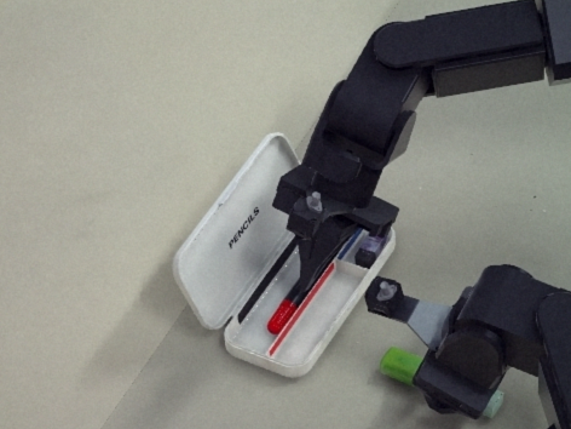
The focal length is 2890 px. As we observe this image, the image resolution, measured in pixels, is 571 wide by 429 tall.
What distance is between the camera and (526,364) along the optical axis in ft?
7.973

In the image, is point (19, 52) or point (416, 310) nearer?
point (416, 310)

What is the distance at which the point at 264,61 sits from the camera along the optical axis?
9.608 ft

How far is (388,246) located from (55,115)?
0.390 metres

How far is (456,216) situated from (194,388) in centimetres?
32.2

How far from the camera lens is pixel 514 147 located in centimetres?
282.8

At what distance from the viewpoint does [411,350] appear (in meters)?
2.651

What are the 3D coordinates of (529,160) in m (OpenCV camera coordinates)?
(0.237, -0.052, 2.814)

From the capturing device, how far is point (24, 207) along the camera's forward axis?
110.22 inches

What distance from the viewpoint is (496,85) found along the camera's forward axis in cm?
263.0

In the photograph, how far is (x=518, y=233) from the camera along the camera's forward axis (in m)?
2.748

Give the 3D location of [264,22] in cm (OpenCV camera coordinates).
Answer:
(-2.2, -19.7, 296.9)

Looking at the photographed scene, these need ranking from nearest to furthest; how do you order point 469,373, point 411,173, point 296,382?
1. point 469,373
2. point 296,382
3. point 411,173

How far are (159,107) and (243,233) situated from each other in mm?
250

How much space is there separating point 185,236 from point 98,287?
102 millimetres

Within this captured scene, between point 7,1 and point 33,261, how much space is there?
37.3 centimetres

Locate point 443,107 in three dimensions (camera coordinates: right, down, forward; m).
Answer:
(0.157, -0.106, 2.871)

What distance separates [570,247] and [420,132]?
211 millimetres

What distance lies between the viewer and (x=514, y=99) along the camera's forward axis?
287.4 centimetres

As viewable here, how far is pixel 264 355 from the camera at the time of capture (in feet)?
8.623

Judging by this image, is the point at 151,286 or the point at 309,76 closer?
the point at 151,286

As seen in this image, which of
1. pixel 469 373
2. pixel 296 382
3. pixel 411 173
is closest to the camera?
pixel 469 373
